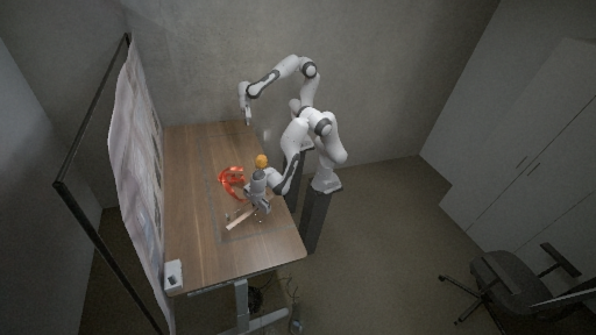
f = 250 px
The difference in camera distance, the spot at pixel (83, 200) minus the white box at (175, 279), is 0.94 m.
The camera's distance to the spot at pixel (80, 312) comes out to 1.83 m.
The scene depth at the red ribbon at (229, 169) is 1.87 m.
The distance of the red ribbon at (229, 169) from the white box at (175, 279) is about 0.85 m.
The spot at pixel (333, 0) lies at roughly 2.01 m from the camera.
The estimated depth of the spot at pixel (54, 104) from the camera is 1.80 m.
